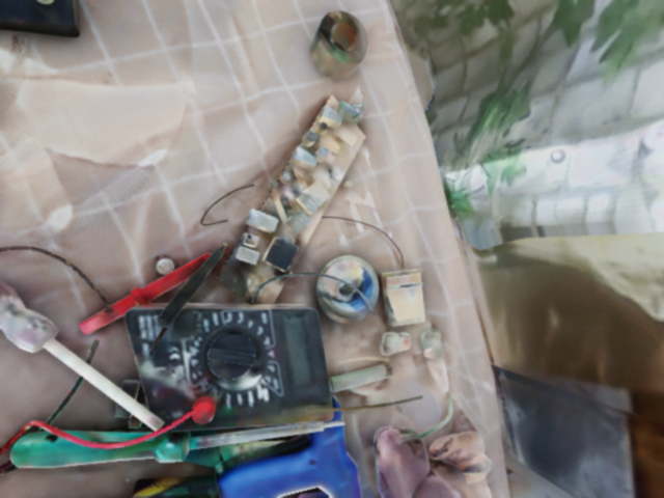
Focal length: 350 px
Estimate, in the real 3D scene, the distance from the long brown circuit board at (300, 203) to the point at (333, 411). Report lengths in centimeters.

15.2 centimeters

Let me know the depth of the long brown circuit board at (300, 203). Report lengths in centimeters.

26.5 centimeters

Based on this photo, what's the distance between the purple clear screwdriver at (14, 322) and the tape roll at (346, 22) in centimeters?

29.4 centimeters

distance from camera to the point at (18, 298) in centimeters?

19.6 centimeters

is the camera less than 60 centimeters away from the tape roll at (346, 22)
Reply YES or NO.

YES

